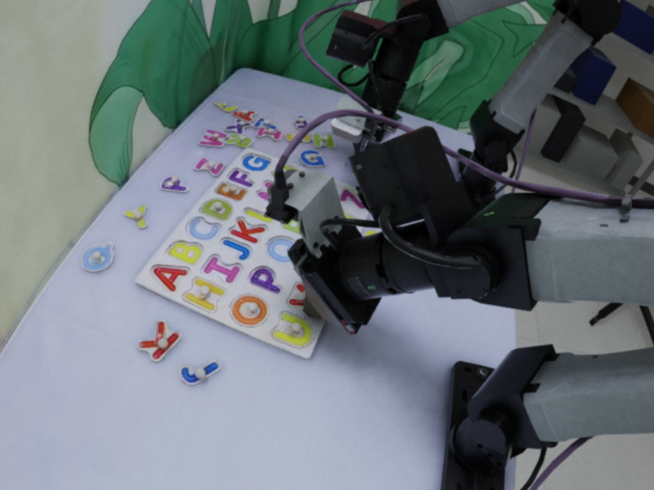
From this vantage point, how far off is the alphabet board seen at [195, 249]? Use a full sentence. Answer: Measured from the camera, the alphabet board seen at [195, 249] is 516 millimetres away.
What's the distance from my viewpoint to point [209, 199]? Use a full sentence. Answer: Seen from the camera, point [209, 199] lies at a depth of 573 millimetres.
depth of point [444, 470]
Use a full sentence. Answer: The z-distance from the camera to point [444, 470] is 374 millimetres.
Is point [462, 239] more remote from the camera than point [132, 287]? Answer: No.
point [538, 112] further than 1000 millimetres from cam Answer: Yes.
Has point [281, 126] got more than 2000 millimetres of space between it and the camera? Answer: No.
Camera distance of point [39, 309]? Use a full sentence. Answer: The estimated depth of point [39, 309] from the camera is 417 millimetres.
